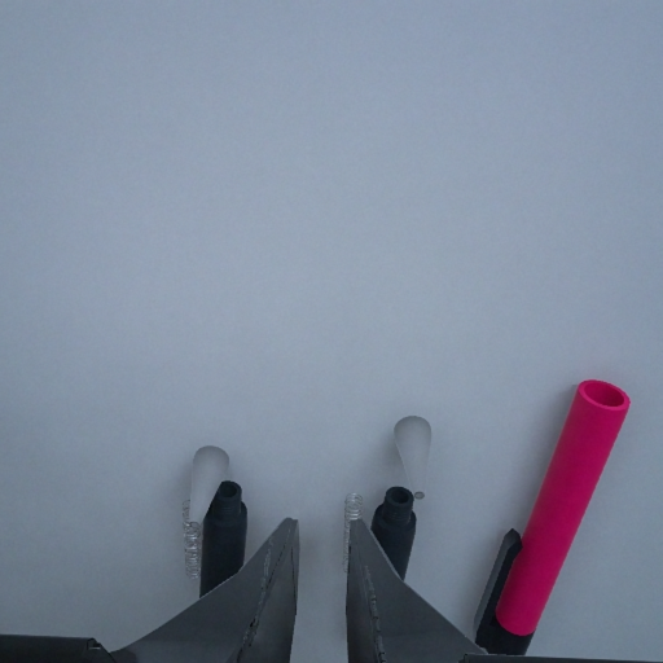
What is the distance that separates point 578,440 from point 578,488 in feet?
0.037

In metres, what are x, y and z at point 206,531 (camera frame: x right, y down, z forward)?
(-0.027, 0.044, 0.151)

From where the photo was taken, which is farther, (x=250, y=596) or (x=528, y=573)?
(x=528, y=573)

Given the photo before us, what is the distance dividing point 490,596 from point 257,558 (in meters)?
0.072

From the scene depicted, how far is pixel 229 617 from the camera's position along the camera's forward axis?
0.090 m

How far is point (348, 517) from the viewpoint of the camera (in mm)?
153

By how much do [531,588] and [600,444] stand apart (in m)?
0.042

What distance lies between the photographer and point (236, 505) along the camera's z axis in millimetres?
149

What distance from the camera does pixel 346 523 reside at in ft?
0.508

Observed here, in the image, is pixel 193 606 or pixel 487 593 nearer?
pixel 193 606

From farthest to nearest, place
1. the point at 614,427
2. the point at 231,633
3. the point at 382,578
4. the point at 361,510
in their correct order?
the point at 361,510 → the point at 614,427 → the point at 382,578 → the point at 231,633

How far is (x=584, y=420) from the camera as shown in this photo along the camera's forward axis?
13.2 cm

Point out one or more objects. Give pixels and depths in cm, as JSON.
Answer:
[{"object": "pink pen barrel", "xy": [566, 487], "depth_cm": 14.0}]

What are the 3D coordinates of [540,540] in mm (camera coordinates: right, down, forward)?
(45, 45, 148)

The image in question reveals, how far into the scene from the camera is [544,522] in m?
0.146

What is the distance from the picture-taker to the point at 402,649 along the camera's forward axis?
80 mm

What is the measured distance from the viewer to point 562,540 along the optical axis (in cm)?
14.7
